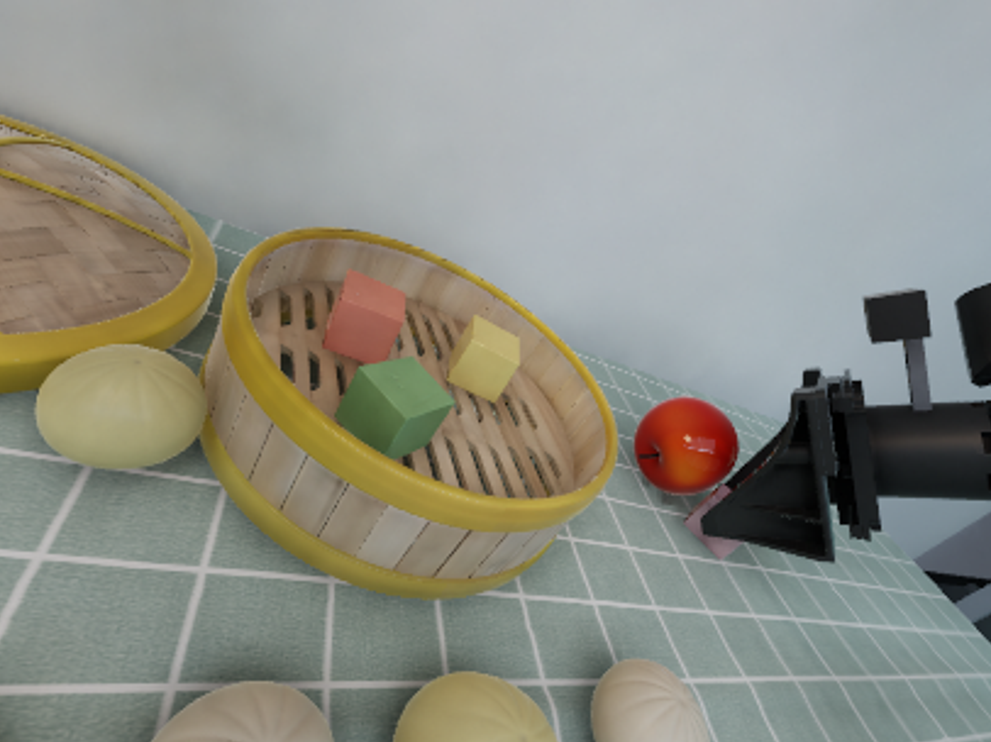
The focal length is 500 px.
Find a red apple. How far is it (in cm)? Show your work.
Pixel: (677, 452)
Edges: (649, 481), (721, 410)
Size in pixels = √((721 − 649)² + (481 − 410)²) = 101 px
True size ≈ 7.5 cm
Depth = focal length × true size ÷ size in pixels = 500 × 7.5 ÷ 101 = 37.1 cm
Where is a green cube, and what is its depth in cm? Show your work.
Pixel: (403, 394)
Edges: (354, 376), (436, 431)
Size in pixels = √((436 − 354)² + (431 − 376)²) = 99 px
True size ≈ 4.7 cm
Depth = focal length × true size ÷ size in pixels = 500 × 4.7 ÷ 99 = 23.7 cm
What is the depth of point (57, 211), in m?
0.24
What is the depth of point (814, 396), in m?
0.28
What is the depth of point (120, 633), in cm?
15.6
